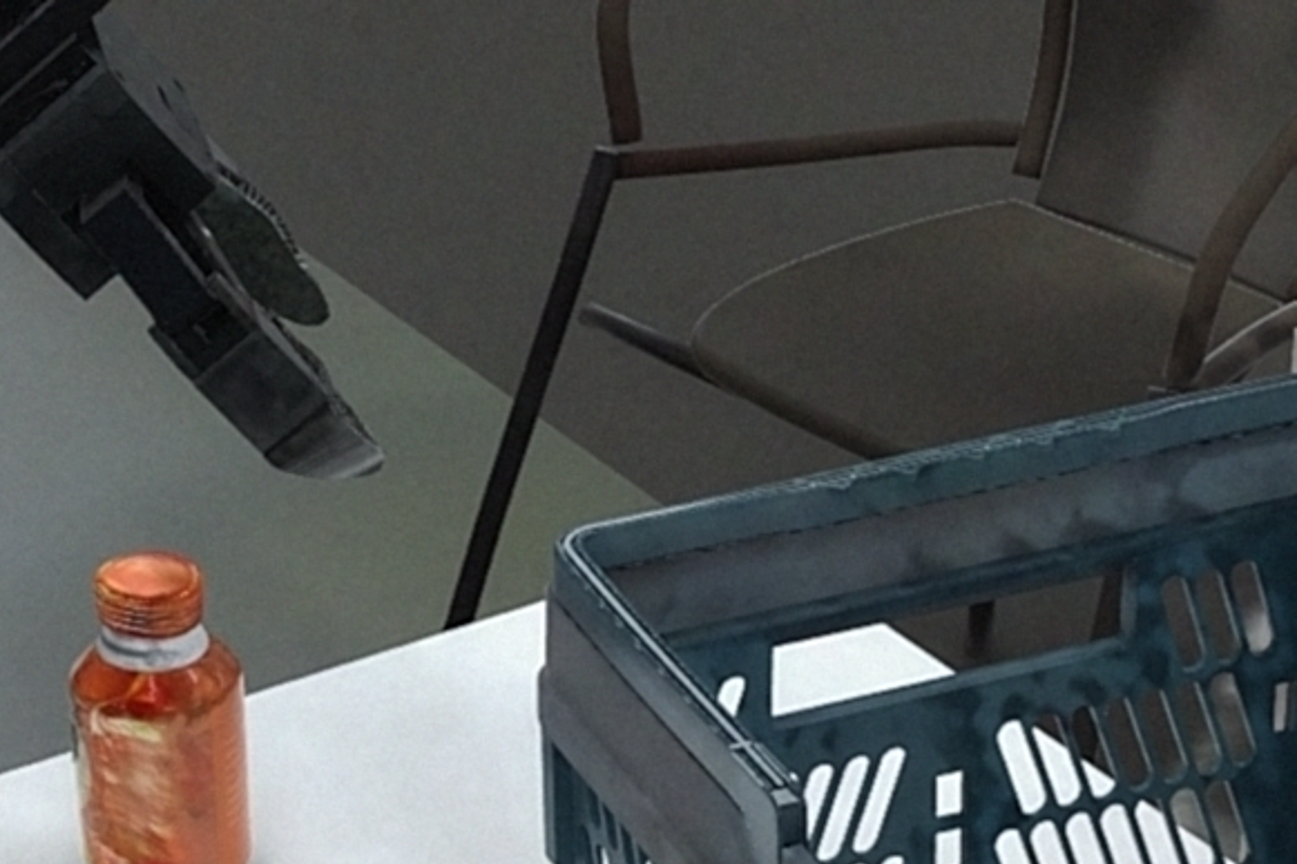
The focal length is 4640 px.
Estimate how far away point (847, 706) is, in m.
1.52
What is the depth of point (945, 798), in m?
1.78
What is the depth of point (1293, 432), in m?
1.53
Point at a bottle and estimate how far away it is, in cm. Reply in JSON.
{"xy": [177, 775], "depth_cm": 170.2}
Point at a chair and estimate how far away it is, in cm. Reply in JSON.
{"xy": [1052, 286], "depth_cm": 315.1}
